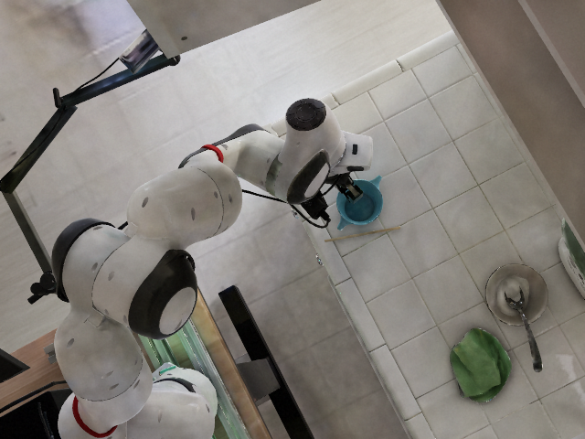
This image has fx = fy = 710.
The camera sees the grey bowl at column 534, row 286 at a depth of 4.8 feet.
Between point column 283, row 346 and the green cloth at column 493, row 369, the one closer to the camera is the green cloth at column 493, row 369.
Point column 91, row 31 appears at a camera distance of 8.7 feet.
